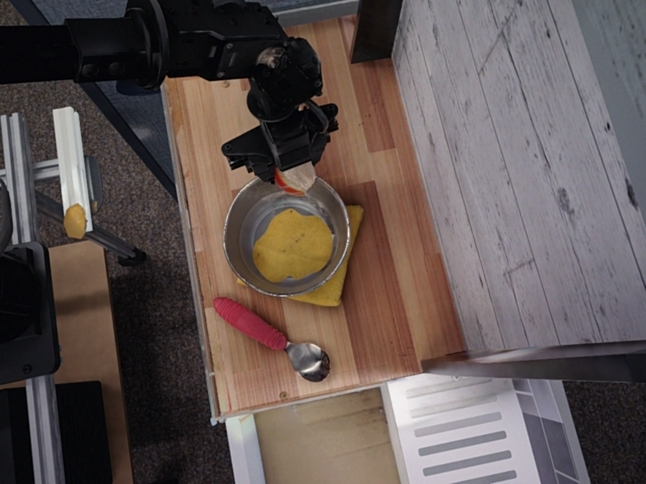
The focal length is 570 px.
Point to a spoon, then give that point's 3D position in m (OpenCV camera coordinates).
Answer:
[311,360], at (-0.011, 0.116, 0.555)

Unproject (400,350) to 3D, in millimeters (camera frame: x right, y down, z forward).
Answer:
(76, 106, 558)

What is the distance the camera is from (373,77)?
2.025 ft

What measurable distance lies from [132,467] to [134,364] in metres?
0.236

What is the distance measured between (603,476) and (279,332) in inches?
31.37

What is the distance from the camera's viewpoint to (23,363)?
0.547m

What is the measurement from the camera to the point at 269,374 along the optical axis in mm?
555

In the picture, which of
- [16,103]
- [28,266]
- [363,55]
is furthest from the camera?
[16,103]

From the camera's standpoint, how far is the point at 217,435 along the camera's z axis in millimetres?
1049

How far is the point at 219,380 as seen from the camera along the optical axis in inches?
21.83

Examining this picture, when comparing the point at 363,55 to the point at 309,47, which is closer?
the point at 309,47

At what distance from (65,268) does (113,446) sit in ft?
0.975

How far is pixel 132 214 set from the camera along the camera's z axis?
3.728 feet

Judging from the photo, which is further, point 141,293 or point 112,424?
point 141,293

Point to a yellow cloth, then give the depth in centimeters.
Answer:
(284, 242), 56.8 centimeters

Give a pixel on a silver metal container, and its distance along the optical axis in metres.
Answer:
(244, 226), 0.566 metres

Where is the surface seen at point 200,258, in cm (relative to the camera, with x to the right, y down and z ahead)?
(-12.4, 1.6, 57.9)

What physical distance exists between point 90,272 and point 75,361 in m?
0.144

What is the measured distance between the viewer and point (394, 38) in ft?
1.919

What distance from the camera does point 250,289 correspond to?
572mm
